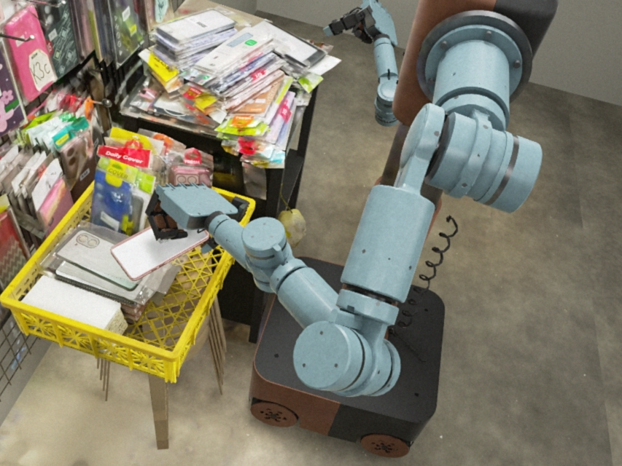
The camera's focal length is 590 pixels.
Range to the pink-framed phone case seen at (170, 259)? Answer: Estimated at 1.08m.
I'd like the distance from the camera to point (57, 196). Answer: Somewhere near 1.25m.
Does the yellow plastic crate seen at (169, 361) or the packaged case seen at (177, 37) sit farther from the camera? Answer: That would be the packaged case.
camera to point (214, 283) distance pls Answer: Close to 1.13m.
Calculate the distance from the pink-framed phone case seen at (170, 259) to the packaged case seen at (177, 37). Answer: Estimated: 0.51m.
